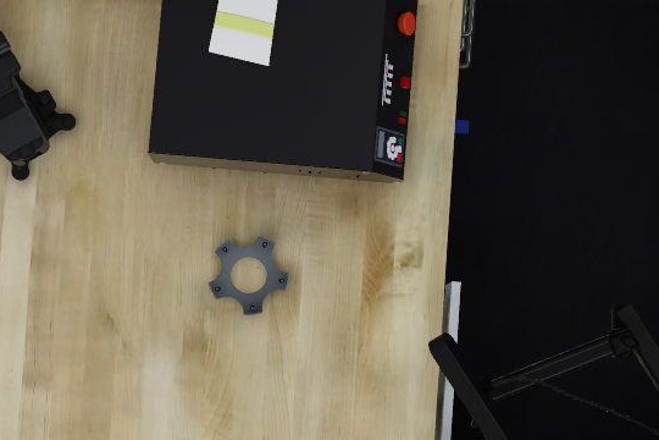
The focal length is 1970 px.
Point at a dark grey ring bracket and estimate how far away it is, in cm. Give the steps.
Position in the image: (217, 289)
Edge pixels: (219, 275), (289, 275)
Span in pixels = 289 - 219 = 70 px
True span ≈ 9.9 cm
Distance from the camera = focal length × true span / span in pixels = 1970 × 9.9 / 70 = 278.6 cm
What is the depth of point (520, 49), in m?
3.683
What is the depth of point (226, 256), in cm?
275.7
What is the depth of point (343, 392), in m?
2.754
